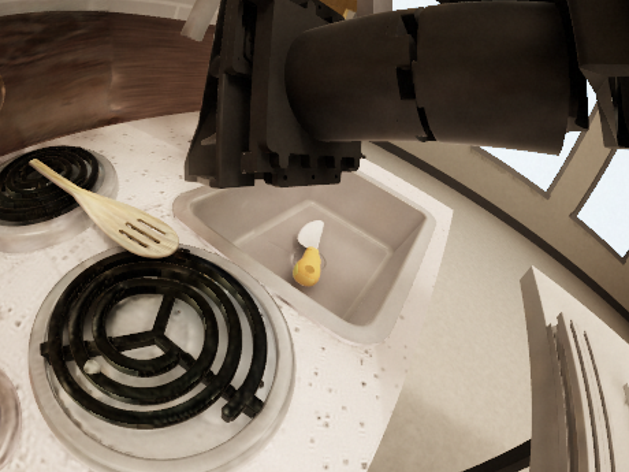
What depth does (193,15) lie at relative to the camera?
172mm

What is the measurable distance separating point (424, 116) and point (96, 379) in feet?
0.510

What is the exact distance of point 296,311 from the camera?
17.5cm

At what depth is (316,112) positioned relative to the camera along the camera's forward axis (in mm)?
114

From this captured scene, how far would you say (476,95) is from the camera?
7.4 centimetres

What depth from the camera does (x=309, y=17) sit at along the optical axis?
0.378 feet

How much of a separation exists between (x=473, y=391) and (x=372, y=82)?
1153 mm

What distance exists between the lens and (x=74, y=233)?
0.497 ft

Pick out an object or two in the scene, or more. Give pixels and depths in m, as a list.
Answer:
- knife (311, 264): 0.290 m
- wooden slotted spatula (103, 214): 0.148 m

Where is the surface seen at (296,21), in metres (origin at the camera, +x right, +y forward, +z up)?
(-0.009, 0.110, 0.094)

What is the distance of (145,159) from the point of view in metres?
0.251

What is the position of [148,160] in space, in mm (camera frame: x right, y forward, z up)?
(-158, 251, 71)

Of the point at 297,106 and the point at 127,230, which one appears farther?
the point at 127,230

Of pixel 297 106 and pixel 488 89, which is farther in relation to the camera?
pixel 297 106

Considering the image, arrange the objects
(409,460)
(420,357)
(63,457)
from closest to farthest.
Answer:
(63,457) < (409,460) < (420,357)

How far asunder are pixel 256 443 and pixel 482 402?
111.3 centimetres

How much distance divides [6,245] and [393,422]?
907 millimetres

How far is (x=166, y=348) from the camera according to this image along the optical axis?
0.115 m
